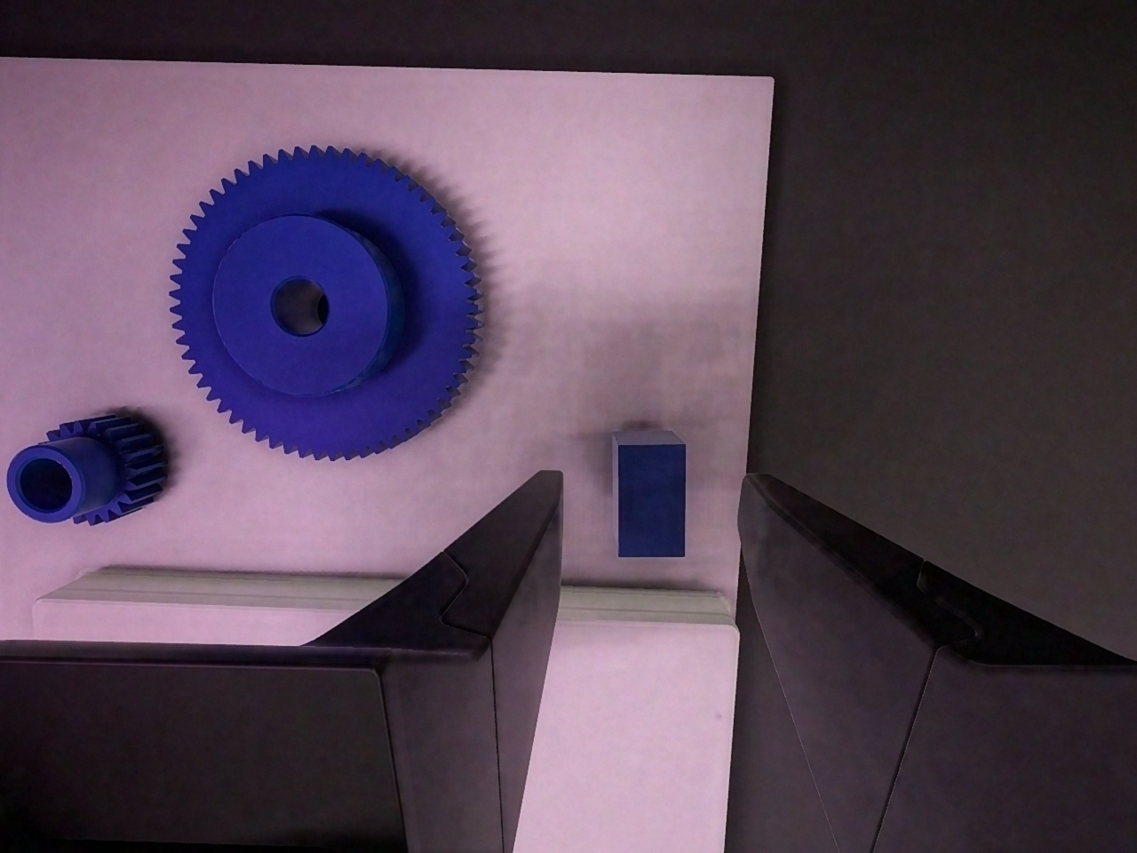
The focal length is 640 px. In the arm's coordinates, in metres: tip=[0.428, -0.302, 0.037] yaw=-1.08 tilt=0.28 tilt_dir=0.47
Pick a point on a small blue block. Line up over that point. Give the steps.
Small blue block: at (656, 499)
Where the gripper would land: (647, 492)
Gap right in the image ≈ 0.002 m
Gap up in the image ≈ -0.001 m
Image right, in the arm's axes = (cos(yaw), sin(yaw)) = (cos(-1.08), sin(-1.08)) = (0.471, -0.882)
Image up, in the arm's axes = (-sin(yaw), cos(yaw)) = (0.882, 0.471)
Move = gap right × image right + gap up × image up = 0.002 × (0.471, -0.882) + (-0.001) × (0.882, 0.471) = (0.000, -0.002) m
New position = tip + move = (0.428, -0.302) + (0.000, -0.002) = (0.428, -0.304) m
Length of the move = √(0.000² + (-0.002)²) = 0.002 m
Lined up before the move (within 0.02 m)? 0.002 < 0.02, so yes
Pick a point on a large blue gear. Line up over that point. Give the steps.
Large blue gear: at (274, 283)
Where the gripper would land: (647, 492)
Gap right in the image ≈ -0.069 m
Gap up in the image ≈ 0.037 m
Image right, in the arm's axes = (cos(yaw), sin(yaw)) = (cos(-1.08), sin(-1.08)) = (0.471, -0.882)
Image up, in the arm's axes = (-sin(yaw), cos(yaw)) = (0.882, 0.471)
Move = gap right × image right + gap up × image up = -0.069 × (0.471, -0.882) + 0.037 × (0.882, 0.471) = (0.000, 0.078) m
New position = tip + move = (0.428, -0.302) + (0.000, 0.078) = (0.428, -0.224) m
Length of the move = √(0.000² + 0.078²) = 0.078 m
Lined up before the move (within 0.02 m)? 0.078 ≥ 0.02, so no
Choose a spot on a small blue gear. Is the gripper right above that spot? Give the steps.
Small blue gear: at (109, 489)
Where the gripper would land: (647, 492)
Gap right in the image ≈ -0.108 m
Gap up in the image ≈ -0.005 m
Image right, in the arm's axes = (cos(yaw), sin(yaw)) = (cos(-1.08), sin(-1.08)) = (0.471, -0.882)
Image up, in the arm's axes = (-sin(yaw), cos(yaw)) = (0.882, 0.471)
Move = gap right × image right + gap up × image up = -0.108 × (0.471, -0.882) + (-0.005) × (0.882, 0.471) = (-0.055, 0.093) m
New position = tip + move = (0.428, -0.302) + (-0.055, 0.093) = (0.373, -0.209) m
Length of the move = √((-0.055)² + 0.093²) = 0.108 m
Lined up (within 0.02 m)? 0.108 ≥ 0.02, so no
